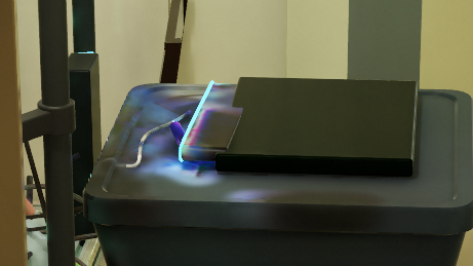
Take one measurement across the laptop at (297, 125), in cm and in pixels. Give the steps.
True size ≈ 28.7 cm
Endpoints: (171, 123), (415, 128)
Size in the image = √((415 − 171)² + (128 − 123)²) = 244 px
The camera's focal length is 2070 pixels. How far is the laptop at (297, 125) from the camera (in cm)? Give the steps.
Distance = focal length × true size / size in the image = 2070 × 28.7 / 244 = 243.5 cm
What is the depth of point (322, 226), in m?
2.270
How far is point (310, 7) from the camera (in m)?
3.689
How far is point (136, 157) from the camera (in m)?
2.417
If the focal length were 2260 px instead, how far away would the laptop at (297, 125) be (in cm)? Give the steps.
Distance = focal length × true size / size in the image = 2260 × 28.7 / 244 = 265.8 cm
